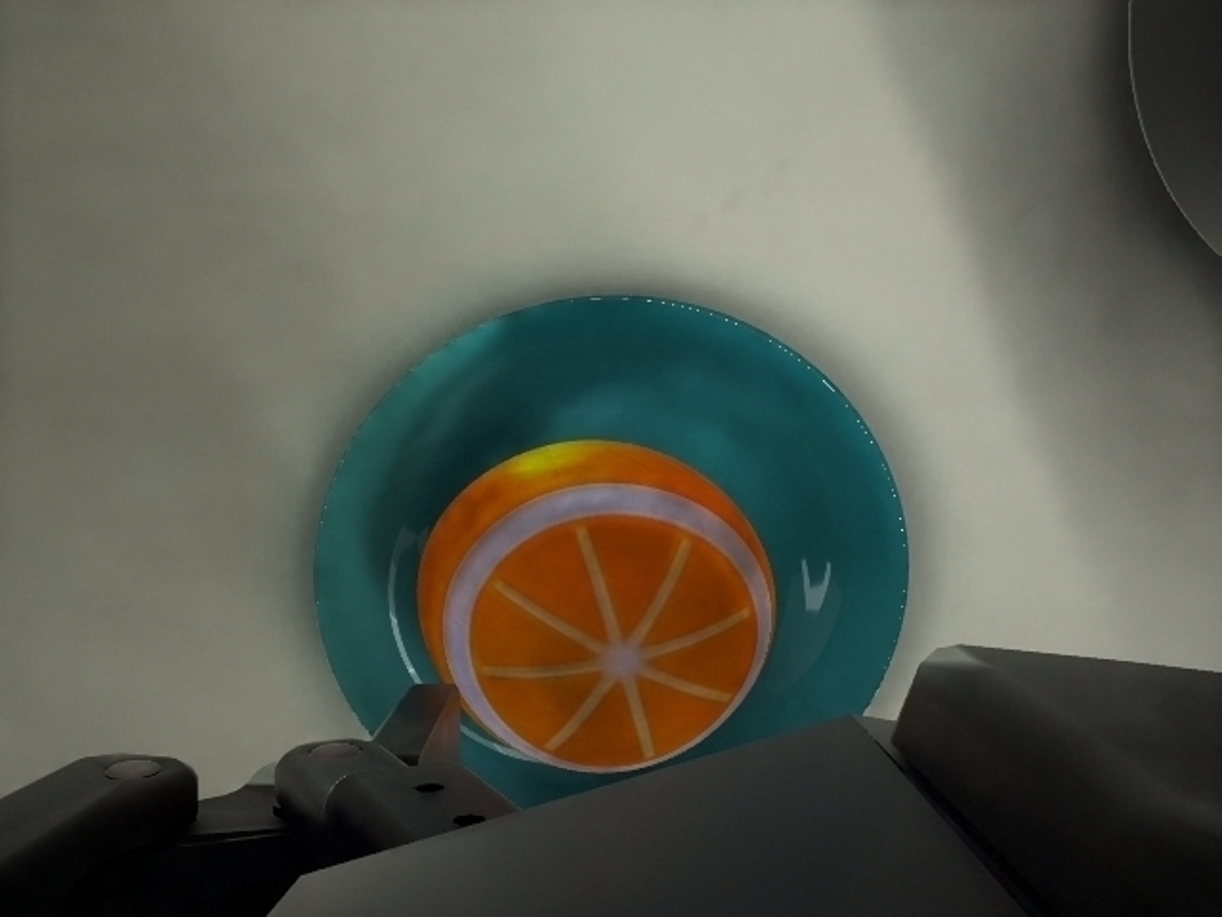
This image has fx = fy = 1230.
- What would you say the width of the toy half orange at (652,650) is?
- 5.4 centimeters
